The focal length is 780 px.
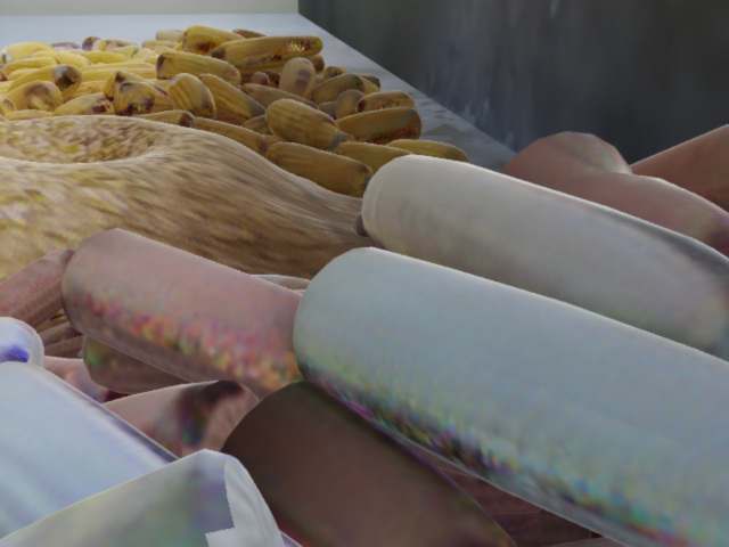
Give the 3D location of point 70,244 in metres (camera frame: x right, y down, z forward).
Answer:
(-0.237, -0.023, 0.630)

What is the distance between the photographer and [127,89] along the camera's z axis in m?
1.067

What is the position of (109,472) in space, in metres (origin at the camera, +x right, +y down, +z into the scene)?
(-0.054, 0.042, 0.166)

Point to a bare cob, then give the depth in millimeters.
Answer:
(661, 409), 132 millimeters

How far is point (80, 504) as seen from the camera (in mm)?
128

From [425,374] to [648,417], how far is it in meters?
0.047

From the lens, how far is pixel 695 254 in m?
0.172

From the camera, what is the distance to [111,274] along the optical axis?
0.232 metres

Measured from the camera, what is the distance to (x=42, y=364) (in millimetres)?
334

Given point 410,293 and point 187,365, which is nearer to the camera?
point 410,293

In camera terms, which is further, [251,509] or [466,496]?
[466,496]

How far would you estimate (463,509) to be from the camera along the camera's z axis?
16.2 centimetres

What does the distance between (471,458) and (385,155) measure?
866 millimetres

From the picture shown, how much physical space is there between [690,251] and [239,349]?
0.392ft

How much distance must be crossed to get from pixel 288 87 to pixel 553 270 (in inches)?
48.95

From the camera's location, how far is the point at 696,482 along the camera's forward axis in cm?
12.5

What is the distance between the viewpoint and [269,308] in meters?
0.223

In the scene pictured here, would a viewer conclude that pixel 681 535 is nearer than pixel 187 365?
Yes
